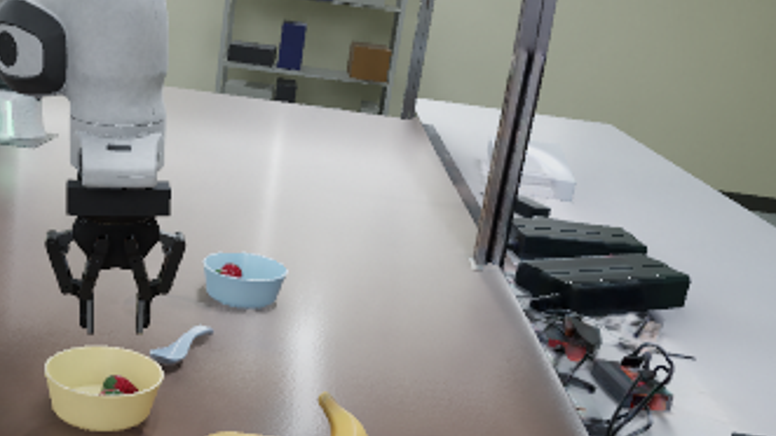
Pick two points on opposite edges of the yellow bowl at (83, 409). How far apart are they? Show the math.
True size: about 10.4 cm
Edges: (49, 389), (157, 389)
Size in pixels = 157 - 49 = 108 px
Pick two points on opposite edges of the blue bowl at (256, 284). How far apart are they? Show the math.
True size: about 10.5 cm
Edges: (206, 281), (283, 281)
Size in pixels = 283 - 206 = 77 px
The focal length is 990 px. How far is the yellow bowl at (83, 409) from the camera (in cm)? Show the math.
Distance from the camera = focal length * true size / size in pixels = 990 * 10.4 / 108 = 95.3 cm
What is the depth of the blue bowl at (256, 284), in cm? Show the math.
Distance from the camera = focal length * true size / size in pixels = 990 * 10.5 / 77 = 135.0 cm
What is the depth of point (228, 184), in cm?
201.3
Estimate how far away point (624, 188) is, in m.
2.547
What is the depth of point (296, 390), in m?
1.117
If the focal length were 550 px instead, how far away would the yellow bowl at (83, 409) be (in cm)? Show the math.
Distance from the camera = focal length * true size / size in pixels = 550 * 10.4 / 108 = 53.0 cm
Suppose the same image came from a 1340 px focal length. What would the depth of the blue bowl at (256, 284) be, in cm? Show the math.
Distance from the camera = focal length * true size / size in pixels = 1340 * 10.5 / 77 = 182.7 cm
